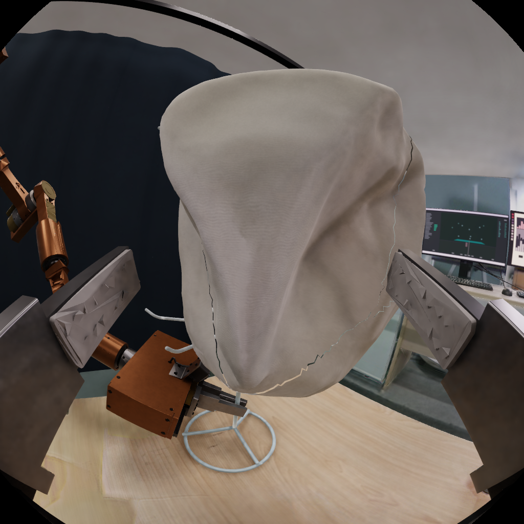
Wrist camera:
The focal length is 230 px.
Straight-line distance, gripper fingertips to the surface at 133,382?
Answer: The fingertips are 9.2 inches from the surface at 133,382.
What is the distance that the fingertips are from the white wire hook stand at 256,461?
Answer: Distance is 12.0 inches.
To line the hand up with the surface at 384,187, how far left or right, and how far up or down?
Answer: 2.6 inches right and 0.9 inches up.
What lateral and vertical jog brings the TCP onto the line toward the surface at 213,106?
Answer: About 0.7 inches left and 2.1 inches up.
